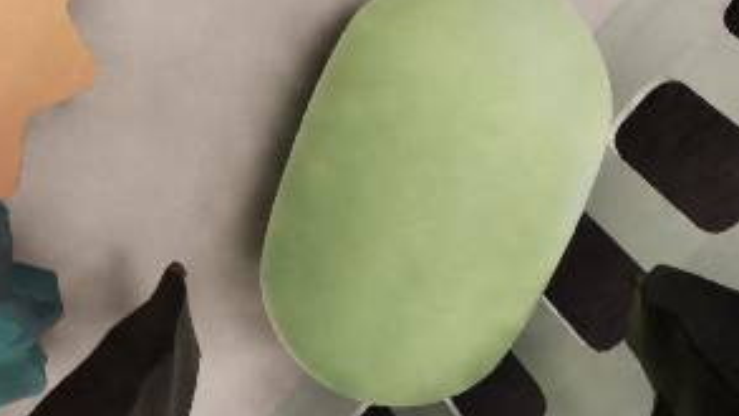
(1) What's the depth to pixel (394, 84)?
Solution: approximately 10.4 cm
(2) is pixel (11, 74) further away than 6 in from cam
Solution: no
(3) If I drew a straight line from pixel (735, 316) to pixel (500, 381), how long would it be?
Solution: approximately 13.2 cm
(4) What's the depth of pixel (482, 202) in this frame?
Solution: approximately 10.6 cm
